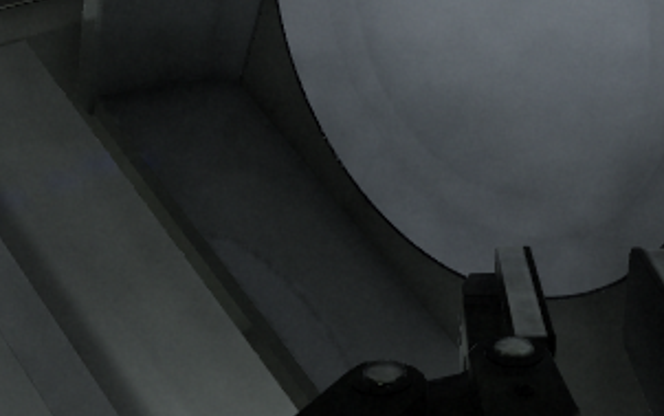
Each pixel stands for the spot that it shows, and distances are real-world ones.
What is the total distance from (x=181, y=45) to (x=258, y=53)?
0.04 meters

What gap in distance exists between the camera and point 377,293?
0.40 meters

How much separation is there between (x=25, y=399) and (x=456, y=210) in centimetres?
16.1

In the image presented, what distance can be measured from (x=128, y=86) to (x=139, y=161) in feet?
0.13

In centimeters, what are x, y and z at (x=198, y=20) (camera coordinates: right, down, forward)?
(-5.9, -8.5, 40.8)

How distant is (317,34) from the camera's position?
36.0cm

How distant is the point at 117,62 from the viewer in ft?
1.34

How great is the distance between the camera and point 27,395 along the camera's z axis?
288mm

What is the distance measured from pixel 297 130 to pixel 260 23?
2.07 inches

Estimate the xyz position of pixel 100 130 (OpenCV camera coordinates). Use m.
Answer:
(-0.122, -0.041, 0.489)

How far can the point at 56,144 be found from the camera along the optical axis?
0.37m

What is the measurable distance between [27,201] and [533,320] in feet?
0.87

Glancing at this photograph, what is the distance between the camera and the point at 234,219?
0.40 m

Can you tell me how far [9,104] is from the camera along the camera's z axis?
378mm

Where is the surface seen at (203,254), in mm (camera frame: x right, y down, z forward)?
(-55, 20, 399)

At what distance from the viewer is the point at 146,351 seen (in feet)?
1.09

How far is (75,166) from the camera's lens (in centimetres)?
37.0

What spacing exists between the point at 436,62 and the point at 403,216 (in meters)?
0.07
